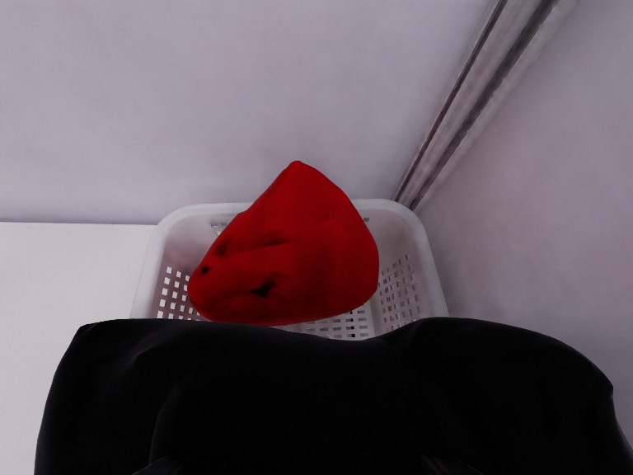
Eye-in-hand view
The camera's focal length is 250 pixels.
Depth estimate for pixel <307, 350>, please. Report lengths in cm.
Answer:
~11.9 cm
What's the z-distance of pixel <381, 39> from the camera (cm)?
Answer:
~16.6 cm
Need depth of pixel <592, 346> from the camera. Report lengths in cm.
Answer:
~11.7 cm
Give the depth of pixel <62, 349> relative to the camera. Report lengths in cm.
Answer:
~29.3 cm
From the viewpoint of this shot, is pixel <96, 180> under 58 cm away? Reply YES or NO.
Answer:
YES
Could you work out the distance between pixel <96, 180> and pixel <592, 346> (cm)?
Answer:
~44.6 cm
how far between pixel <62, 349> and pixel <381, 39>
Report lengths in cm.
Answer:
~44.3 cm
